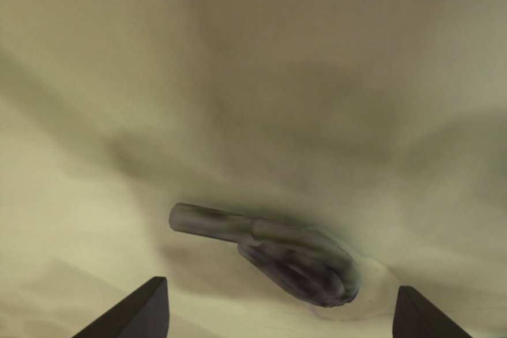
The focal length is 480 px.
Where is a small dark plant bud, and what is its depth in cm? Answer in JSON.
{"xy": [307, 254], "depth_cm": 11.2}
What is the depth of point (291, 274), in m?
0.12
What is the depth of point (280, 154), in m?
0.10
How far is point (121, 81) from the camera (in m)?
0.09
